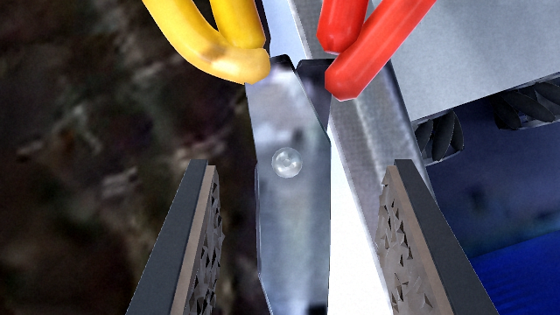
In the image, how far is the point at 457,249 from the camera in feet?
0.275

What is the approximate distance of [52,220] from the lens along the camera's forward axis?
210mm

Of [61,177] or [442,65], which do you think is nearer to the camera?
[61,177]

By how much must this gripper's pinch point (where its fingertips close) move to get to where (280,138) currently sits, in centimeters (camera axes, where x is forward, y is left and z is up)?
(0.3, 0.5, 1.7)

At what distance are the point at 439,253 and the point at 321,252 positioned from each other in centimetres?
4.2

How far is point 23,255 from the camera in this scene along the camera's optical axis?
0.212m

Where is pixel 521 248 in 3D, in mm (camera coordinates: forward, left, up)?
(963, -504, -188)

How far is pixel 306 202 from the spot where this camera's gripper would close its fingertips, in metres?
0.004

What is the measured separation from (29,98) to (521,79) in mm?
674

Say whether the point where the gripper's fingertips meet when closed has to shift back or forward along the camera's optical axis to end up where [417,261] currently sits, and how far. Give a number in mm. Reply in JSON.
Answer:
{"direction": "back", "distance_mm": 32}

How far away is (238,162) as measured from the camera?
21.0 centimetres

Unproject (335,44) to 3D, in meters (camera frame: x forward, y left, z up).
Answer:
(0.116, -0.014, 0.028)

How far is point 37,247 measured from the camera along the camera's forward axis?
212 millimetres

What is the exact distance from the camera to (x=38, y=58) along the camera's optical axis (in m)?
0.204

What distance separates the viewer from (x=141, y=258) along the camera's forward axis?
212 mm

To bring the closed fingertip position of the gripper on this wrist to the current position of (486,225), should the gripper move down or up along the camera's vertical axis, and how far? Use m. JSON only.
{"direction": "down", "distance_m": 0.135}

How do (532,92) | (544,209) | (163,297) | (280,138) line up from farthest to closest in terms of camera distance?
(544,209) > (532,92) > (280,138) > (163,297)

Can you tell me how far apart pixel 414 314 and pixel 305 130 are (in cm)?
5.2

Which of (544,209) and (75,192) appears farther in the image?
(544,209)

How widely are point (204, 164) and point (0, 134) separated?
147mm

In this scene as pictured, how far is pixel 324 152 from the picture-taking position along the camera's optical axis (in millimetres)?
119

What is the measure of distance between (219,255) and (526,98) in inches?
33.28

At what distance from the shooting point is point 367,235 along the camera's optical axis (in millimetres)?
220

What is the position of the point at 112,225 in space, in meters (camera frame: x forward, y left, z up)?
(0.211, 0.076, -0.031)

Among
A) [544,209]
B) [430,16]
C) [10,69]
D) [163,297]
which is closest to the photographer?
[163,297]

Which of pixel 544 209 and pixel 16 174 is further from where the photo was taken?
pixel 544 209

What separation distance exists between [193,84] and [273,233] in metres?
0.107
